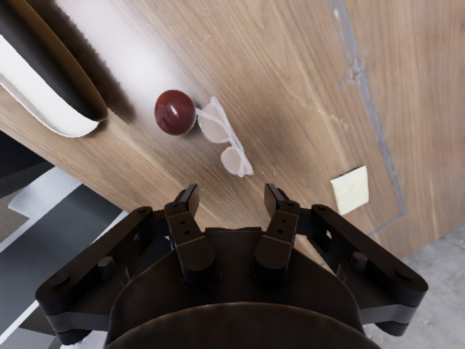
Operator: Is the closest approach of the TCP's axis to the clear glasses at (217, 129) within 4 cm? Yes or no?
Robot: No
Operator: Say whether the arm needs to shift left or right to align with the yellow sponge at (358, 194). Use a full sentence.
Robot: Measured against the claw, the yellow sponge at (358, 194) lies right.
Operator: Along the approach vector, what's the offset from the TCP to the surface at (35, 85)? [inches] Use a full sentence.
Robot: The along-axis distance from the fingertips to the surface at (35, 85) works out to 3.6 in.
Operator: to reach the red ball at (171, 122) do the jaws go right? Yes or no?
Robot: No
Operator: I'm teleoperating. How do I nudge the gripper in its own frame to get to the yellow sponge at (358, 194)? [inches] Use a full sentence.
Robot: The TCP reaches the yellow sponge at (358, 194) after a tool-frame translation of 11.3 in right, 3.5 in down and 7.1 in forward.
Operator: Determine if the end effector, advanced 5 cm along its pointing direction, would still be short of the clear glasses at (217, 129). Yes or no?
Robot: Yes
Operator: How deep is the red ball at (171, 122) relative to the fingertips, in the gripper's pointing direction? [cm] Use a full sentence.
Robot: The forward distance from the fingertips along the approach axis to the red ball at (171, 122) is 7.7 cm.
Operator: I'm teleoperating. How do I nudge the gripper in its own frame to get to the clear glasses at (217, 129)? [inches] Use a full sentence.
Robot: In the end effector's frame, the offset from the fingertips to the clear glasses at (217, 129) is 0.8 in left, 2.1 in up and 4.5 in forward.
